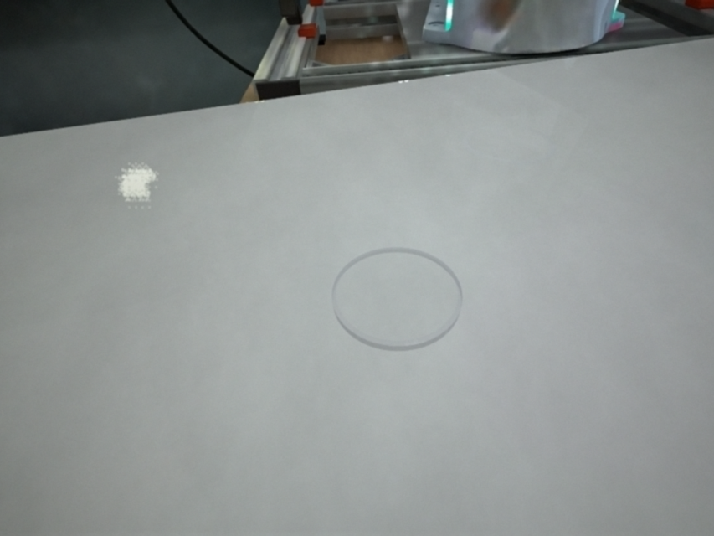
Question: Please give distance of the spot at (356, 53) from the spot at (253, 271).
A) 0.844 m
B) 0.491 m
C) 0.286 m
Answer: B) 0.491 m

Question: Can you tell if the spot at (697, 62) is closer to the camera than the clear disc at (417, 298)?
A) Yes
B) No
Answer: B) No

Question: the spot at (154, 289) or the spot at (356, 53) nearer to camera
A) the spot at (356, 53)
B) the spot at (154, 289)
Answer: B) the spot at (154, 289)

Question: Between the clear disc at (417, 298) and the spot at (328, 69), how far is it?
A) 1.134 m
B) 0.304 m
C) 0.587 m
D) 2.192 m
Answer: B) 0.304 m

Question: Is the spot at (106, 336) in excess of 0.05 m from the lens?
A) No
B) Yes
Answer: B) Yes

Question: If you measured from the camera, would the spot at (328, 69) or the spot at (148, 255) be closer?
A) the spot at (328, 69)
B) the spot at (148, 255)
Answer: B) the spot at (148, 255)

Question: Compute the norm of the vector from the spot at (697, 62) to the spot at (148, 255).
A) 0.476 m
B) 0.236 m
Answer: B) 0.236 m

Question: The spot at (253, 271) is how far from the camera?
A) 0.091 m
B) 0.054 m
Answer: A) 0.091 m

